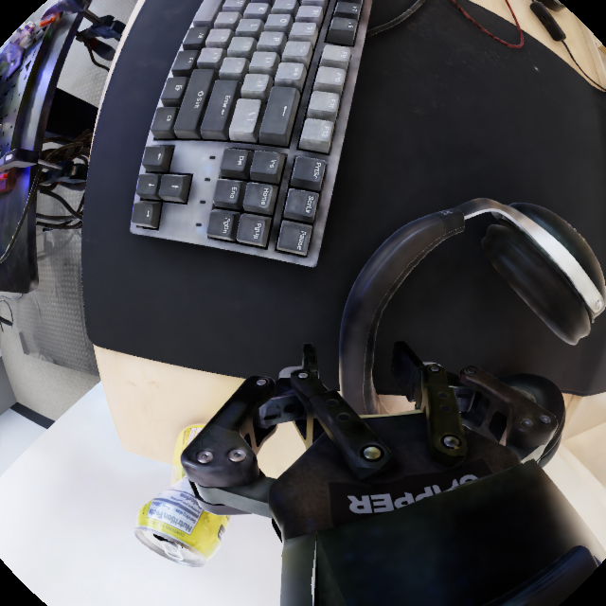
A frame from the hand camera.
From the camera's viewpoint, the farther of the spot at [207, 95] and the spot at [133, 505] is the spot at [133, 505].
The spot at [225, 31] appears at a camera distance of 113 millimetres.
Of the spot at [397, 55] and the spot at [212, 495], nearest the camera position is the spot at [212, 495].
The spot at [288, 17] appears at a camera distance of 108 millimetres.
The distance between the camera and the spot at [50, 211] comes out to 868 millimetres.
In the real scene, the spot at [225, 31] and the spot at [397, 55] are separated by 127 millimetres, point to point.
